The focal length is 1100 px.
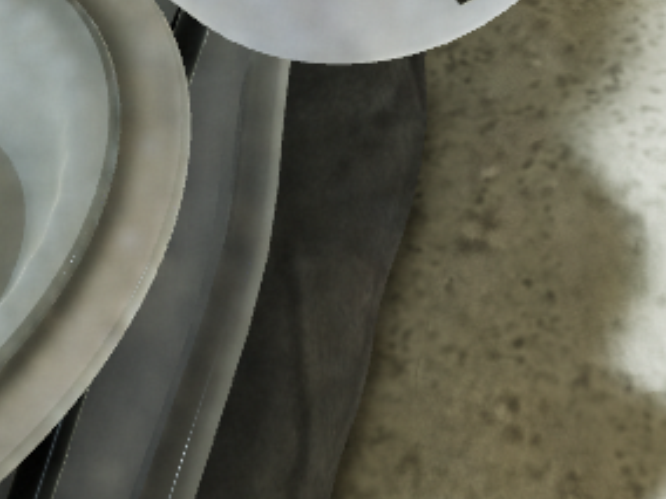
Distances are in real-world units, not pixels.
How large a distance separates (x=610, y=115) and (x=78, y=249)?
0.687 ft

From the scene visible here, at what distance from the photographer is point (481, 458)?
1.070 ft

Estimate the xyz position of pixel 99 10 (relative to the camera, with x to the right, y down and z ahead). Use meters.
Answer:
(-0.065, -0.067, 0.303)

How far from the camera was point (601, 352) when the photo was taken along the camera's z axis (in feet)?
1.11

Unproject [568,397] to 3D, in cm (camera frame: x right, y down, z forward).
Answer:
(7.0, 4.3, 33.2)

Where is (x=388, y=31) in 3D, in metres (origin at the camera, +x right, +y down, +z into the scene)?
(0.012, -0.046, 0.228)

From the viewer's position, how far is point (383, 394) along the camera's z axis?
0.34 metres

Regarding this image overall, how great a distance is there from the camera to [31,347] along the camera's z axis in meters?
0.25

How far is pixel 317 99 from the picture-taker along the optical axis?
399 millimetres

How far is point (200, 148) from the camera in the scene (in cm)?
36.1

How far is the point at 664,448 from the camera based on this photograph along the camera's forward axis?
318mm

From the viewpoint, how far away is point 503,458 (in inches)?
12.80

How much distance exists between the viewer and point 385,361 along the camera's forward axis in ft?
1.14
